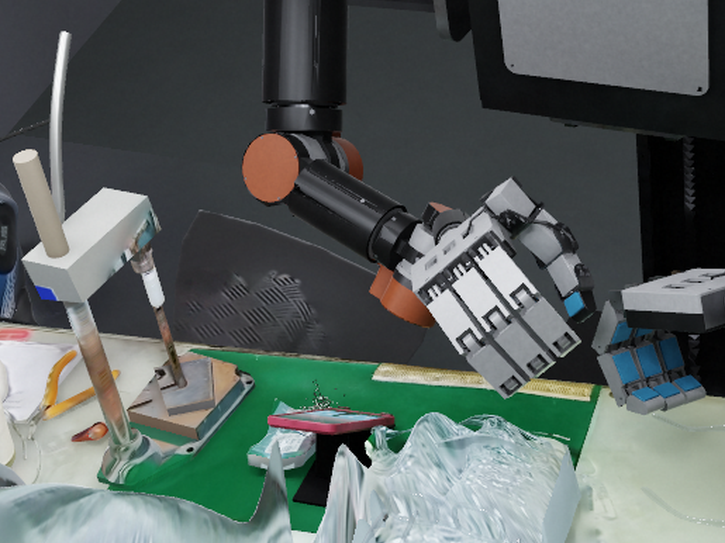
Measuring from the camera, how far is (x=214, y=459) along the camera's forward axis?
5.273 feet

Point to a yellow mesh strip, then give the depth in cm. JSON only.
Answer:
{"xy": [397, 376], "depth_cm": 167.1}

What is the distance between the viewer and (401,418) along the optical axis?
1.614m

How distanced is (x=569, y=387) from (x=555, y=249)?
0.247 m

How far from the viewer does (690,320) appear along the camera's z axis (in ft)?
4.334

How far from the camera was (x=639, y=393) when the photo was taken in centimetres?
143.5

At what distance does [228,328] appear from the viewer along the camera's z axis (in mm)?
2418

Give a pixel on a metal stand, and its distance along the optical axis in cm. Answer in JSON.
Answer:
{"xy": [186, 400], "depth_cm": 163.6}

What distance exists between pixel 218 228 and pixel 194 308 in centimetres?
23.2

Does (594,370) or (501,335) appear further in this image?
(594,370)

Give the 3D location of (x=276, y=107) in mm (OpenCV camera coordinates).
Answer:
(-106, -203, 1760)

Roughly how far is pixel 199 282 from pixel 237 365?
2.714ft

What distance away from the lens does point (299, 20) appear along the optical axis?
1.736 m

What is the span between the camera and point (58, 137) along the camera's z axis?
1.457 m

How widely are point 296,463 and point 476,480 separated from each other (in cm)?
23.1

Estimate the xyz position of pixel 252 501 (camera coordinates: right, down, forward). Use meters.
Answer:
(-0.119, 0.250, 1.544)

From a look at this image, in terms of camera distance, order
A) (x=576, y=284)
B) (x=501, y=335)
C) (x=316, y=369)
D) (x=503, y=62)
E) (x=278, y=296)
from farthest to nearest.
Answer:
(x=278, y=296) > (x=316, y=369) > (x=503, y=62) > (x=576, y=284) > (x=501, y=335)

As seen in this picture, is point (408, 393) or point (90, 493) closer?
point (90, 493)

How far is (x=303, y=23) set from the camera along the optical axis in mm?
1736

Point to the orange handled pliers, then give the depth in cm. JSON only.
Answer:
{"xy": [45, 405], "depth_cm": 171.2}
